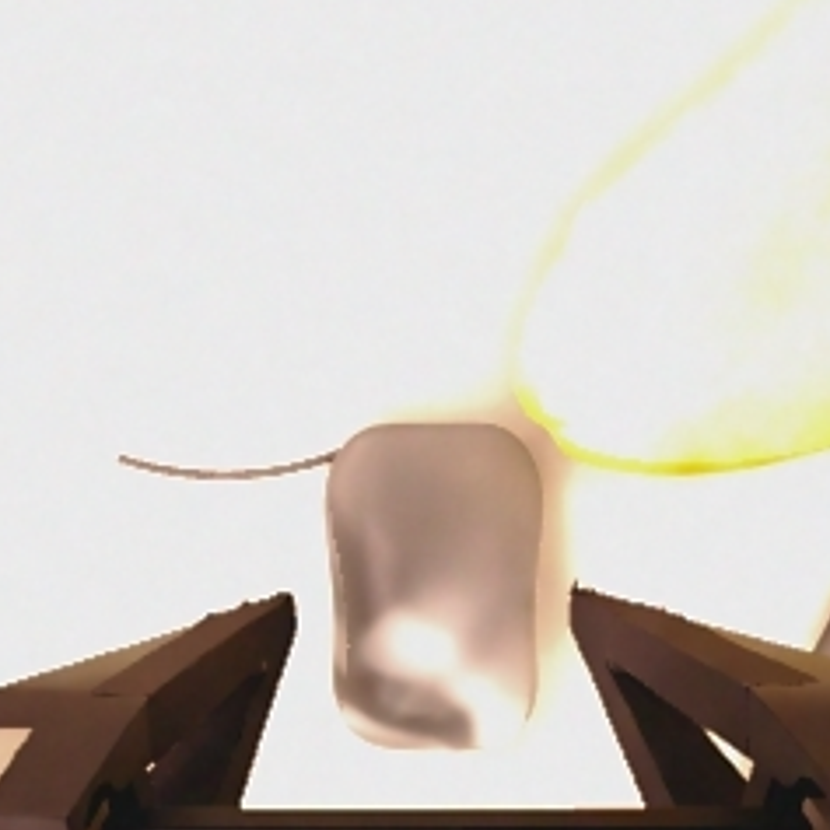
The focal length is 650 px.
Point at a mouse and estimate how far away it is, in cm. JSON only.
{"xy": [453, 621], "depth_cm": 16.3}
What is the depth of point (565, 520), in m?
0.192
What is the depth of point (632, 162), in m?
0.152
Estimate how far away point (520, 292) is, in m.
0.176
